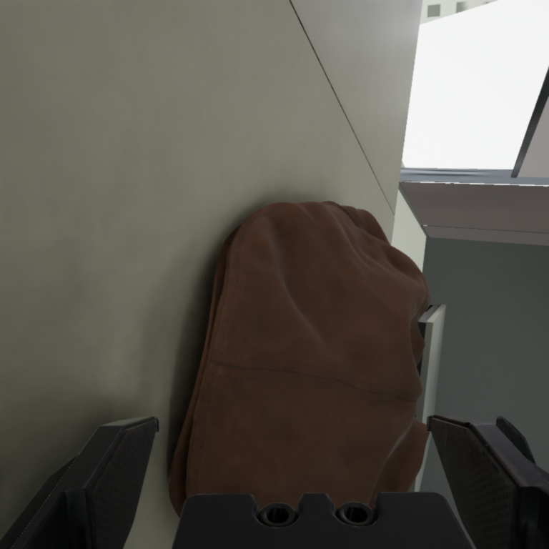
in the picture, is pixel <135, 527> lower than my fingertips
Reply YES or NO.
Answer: YES
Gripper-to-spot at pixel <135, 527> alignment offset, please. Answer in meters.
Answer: left: 0.051, down: 0.040
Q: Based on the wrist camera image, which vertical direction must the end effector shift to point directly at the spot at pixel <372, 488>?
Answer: down
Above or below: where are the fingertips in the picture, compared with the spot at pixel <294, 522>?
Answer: above
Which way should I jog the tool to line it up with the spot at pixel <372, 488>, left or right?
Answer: right
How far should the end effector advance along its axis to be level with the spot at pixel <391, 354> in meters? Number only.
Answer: 0.067
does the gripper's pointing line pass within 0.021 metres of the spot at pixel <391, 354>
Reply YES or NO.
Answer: NO
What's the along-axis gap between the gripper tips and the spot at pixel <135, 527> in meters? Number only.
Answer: 0.005
